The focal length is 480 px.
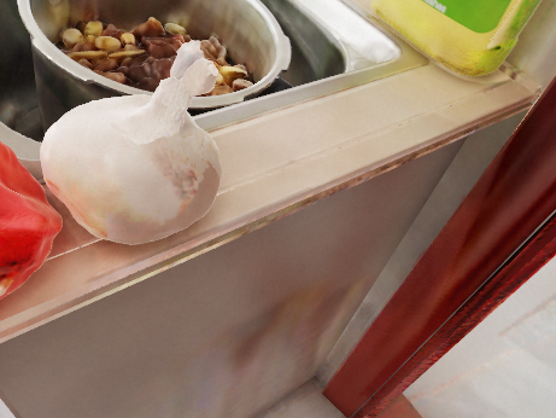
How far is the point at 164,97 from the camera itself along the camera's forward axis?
0.248 m

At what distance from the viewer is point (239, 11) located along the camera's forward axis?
1.888 ft

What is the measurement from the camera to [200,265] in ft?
1.223

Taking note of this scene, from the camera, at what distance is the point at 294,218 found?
418 millimetres

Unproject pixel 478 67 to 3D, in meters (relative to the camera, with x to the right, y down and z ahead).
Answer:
(0.182, -0.129, 0.444)

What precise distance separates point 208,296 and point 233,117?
0.165 meters

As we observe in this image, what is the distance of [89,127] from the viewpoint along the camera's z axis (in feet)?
0.806

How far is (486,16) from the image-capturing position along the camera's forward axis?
1.347 feet

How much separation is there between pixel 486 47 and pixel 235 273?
29.7 cm

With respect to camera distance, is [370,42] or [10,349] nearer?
[10,349]

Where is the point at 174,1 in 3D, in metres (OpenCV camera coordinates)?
(-0.129, -0.255, 0.597)

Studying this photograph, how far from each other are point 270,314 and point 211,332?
3.85 inches

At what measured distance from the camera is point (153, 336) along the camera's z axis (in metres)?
0.411

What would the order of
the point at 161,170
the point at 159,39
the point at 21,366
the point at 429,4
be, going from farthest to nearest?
the point at 159,39, the point at 429,4, the point at 21,366, the point at 161,170

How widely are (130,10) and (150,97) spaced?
382 millimetres

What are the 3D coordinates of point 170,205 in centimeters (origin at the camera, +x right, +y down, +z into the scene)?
(-5.5, -0.1, 24.2)

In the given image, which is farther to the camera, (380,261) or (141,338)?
(380,261)

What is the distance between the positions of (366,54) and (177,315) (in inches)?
12.59

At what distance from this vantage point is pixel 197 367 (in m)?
0.540

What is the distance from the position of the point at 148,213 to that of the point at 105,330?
0.161 metres

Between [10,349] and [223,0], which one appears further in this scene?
[223,0]

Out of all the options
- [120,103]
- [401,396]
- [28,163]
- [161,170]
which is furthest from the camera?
[401,396]

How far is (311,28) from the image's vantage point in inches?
21.32
